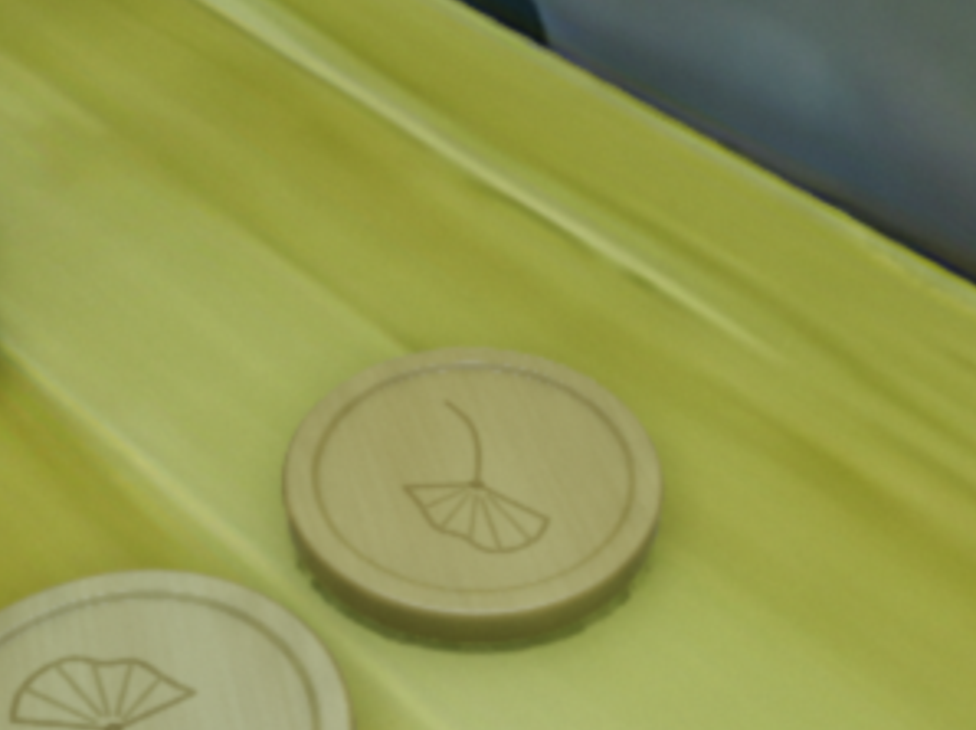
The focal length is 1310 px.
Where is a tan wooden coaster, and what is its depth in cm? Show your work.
Location: (564, 522)
Endpoints: (282, 495), (664, 495)
Apparent size = 664 - 282 = 382 px
Actual size ≈ 7.6 cm
Distance from the camera = focal length · actual size / apparent size = 1310 · 7.6 / 382 = 26.1 cm
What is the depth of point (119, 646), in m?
0.230
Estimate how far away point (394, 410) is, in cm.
27.5
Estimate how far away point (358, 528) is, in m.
0.253
